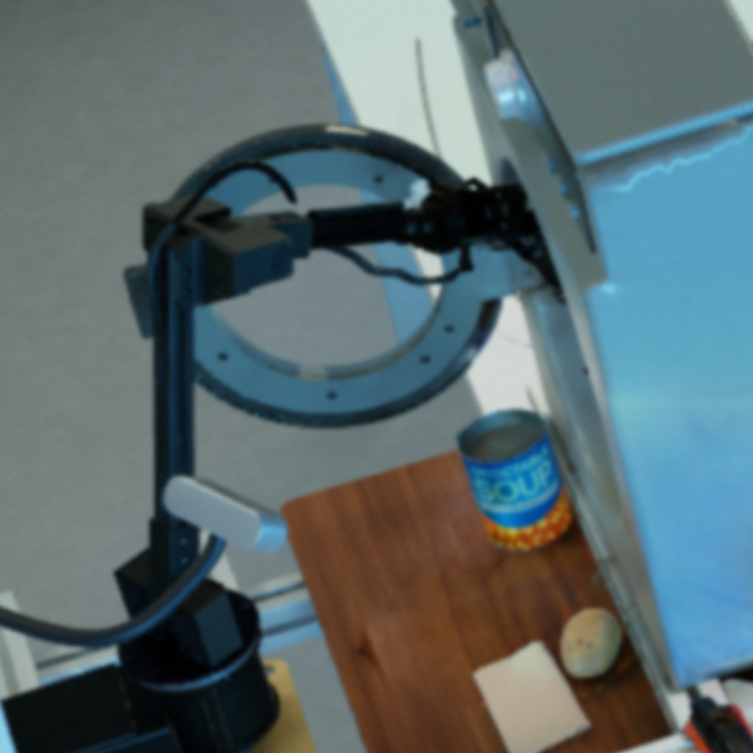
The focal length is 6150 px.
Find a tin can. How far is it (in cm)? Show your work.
Position in the image: (533, 518)
Opposite edges: (476, 506), (562, 481)
Span in the image = sqrt((562 - 476)^2 + (506 - 481)^2) = 90 px
Actual span ≈ 6.5 cm
Depth = focal length * actual span / span in the image = 6150 * 6.5 / 90 = 444.2 cm
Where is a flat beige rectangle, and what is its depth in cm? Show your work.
Position in the image: (533, 718)
Opposite edges: (494, 719), (566, 682)
Span in the image = sqrt((566 - 494)^2 + (719 - 682)^2) = 81 px
Actual span ≈ 5.7 cm
Depth = focal length * actual span / span in the image = 6150 * 5.7 / 81 = 432.8 cm
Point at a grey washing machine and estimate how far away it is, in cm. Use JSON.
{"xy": [632, 221], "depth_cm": 400.1}
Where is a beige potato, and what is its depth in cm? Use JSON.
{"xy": [594, 650], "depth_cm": 430.3}
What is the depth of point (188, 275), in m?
4.07
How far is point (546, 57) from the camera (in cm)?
407.3
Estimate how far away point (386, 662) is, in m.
4.38
